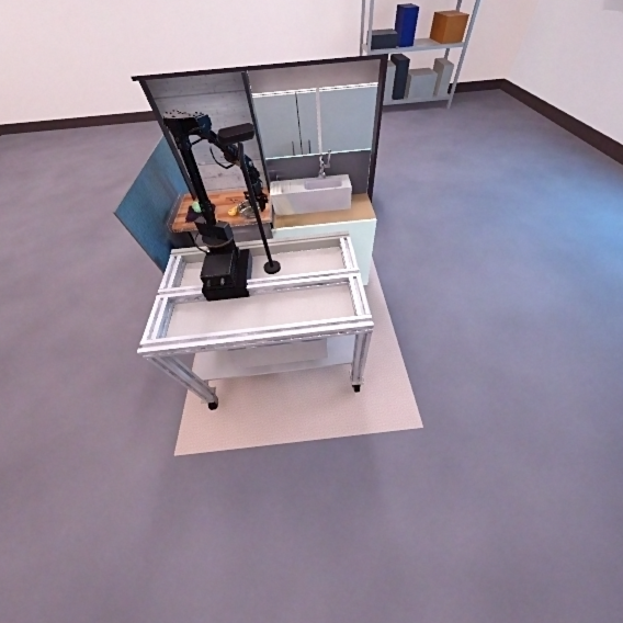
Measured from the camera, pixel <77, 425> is 45 inches away.
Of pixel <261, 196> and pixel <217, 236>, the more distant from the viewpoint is pixel <261, 196>.
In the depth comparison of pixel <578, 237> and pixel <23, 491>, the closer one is pixel <23, 491>.
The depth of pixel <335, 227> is 44 inches.
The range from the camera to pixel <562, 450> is 35 inches.
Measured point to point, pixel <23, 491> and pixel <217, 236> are 48 inches apart.
